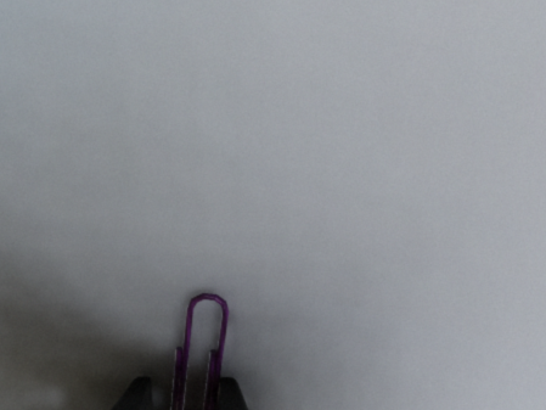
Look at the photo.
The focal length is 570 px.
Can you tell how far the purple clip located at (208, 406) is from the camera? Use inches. 4.9 inches
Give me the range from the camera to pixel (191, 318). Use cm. 11.2 centimeters
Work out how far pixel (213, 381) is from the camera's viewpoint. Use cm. 12.1 centimeters
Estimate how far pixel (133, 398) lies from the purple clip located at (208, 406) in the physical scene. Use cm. 2.0 centimeters
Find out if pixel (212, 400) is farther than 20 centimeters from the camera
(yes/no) no
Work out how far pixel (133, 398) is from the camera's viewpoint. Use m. 0.110 meters
